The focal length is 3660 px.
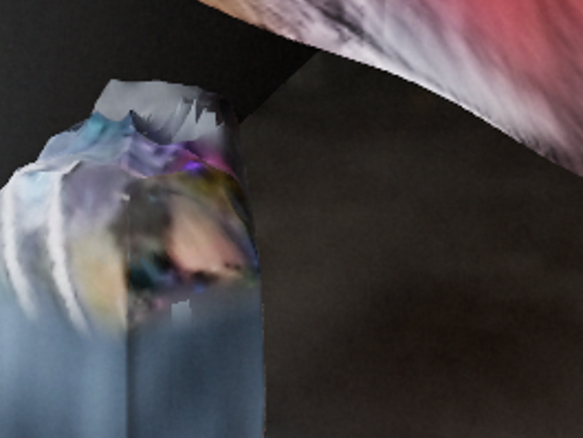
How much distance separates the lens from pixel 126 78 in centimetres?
303.4

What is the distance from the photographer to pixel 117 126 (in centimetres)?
246.4

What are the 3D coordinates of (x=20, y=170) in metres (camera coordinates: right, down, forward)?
(-0.180, -0.032, 2.431)

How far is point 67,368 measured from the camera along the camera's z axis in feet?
7.949

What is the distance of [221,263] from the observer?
2405 millimetres

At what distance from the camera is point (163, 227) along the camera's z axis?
2393 mm

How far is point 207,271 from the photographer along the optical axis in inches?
94.55

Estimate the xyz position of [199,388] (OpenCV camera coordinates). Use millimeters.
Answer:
(-62, 113, 2437)

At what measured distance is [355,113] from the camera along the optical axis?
10.887ft

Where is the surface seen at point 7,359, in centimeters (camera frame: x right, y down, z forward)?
(-18.9, 9.4, 244.0)

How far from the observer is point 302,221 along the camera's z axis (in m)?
3.134

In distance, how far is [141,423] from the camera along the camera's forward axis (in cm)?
243.7
